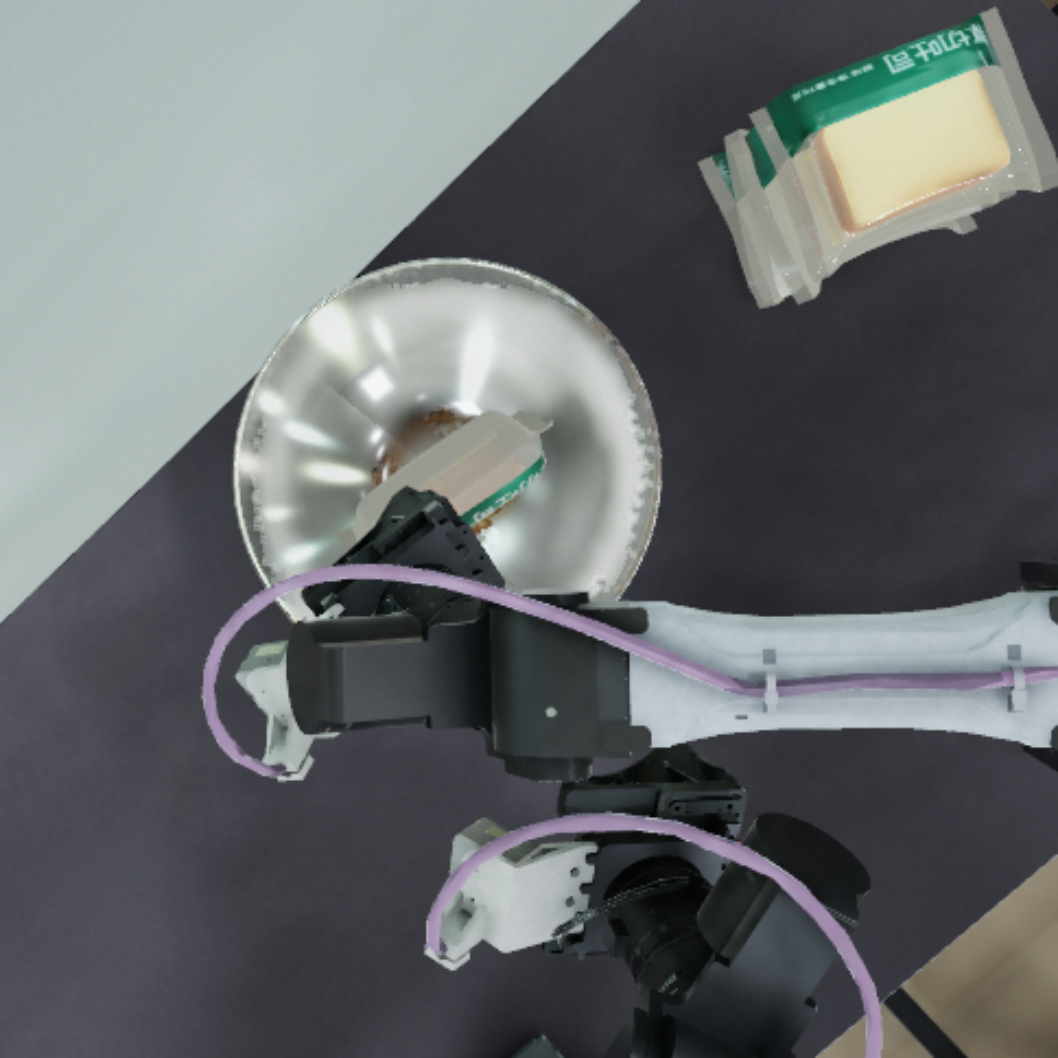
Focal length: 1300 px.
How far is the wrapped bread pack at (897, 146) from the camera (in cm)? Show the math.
True size ≈ 15.8 cm
Edges: (783, 192), (1029, 95)
Apparent size = √((1029 - 783)² + (192 - 95)²) = 264 px
Depth = focal length × true size / apparent size = 1300 × 15.8 / 264 = 77.8 cm
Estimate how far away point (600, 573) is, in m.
0.895
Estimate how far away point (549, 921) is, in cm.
69.9
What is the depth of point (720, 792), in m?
0.699
